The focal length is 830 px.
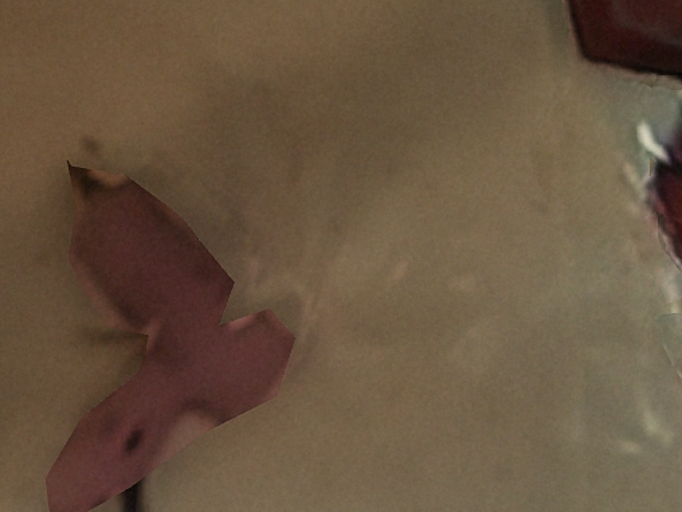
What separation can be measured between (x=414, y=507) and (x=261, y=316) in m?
0.122

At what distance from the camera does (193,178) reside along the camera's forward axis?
0.436 m

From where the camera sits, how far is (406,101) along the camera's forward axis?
0.494 meters

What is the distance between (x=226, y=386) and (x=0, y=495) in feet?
0.335

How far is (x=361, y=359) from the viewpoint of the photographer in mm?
437

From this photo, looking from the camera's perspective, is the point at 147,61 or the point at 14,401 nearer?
the point at 14,401

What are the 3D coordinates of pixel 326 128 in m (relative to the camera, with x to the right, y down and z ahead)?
(-0.008, -0.073, 0.475)

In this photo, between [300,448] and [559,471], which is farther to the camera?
[559,471]

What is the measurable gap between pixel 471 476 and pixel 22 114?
0.291m

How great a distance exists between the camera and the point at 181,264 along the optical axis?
38.5 cm

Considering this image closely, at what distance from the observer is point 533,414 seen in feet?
1.475

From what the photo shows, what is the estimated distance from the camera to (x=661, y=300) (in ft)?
1.608

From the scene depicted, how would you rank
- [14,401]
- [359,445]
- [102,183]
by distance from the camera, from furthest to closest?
1. [359,445]
2. [102,183]
3. [14,401]

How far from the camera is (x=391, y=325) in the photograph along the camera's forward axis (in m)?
0.450

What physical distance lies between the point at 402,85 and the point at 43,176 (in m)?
0.214

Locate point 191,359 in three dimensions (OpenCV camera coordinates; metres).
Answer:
(-0.067, 0.046, 0.370)

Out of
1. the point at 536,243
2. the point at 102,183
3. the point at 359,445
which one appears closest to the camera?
the point at 102,183

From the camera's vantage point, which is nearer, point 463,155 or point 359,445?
point 359,445

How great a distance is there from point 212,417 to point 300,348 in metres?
0.075

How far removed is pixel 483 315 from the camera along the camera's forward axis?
468mm

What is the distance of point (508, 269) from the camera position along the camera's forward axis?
48.0 centimetres

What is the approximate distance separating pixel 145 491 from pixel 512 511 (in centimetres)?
18.3

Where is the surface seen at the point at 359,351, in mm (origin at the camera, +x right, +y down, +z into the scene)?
(9, 50, 438)
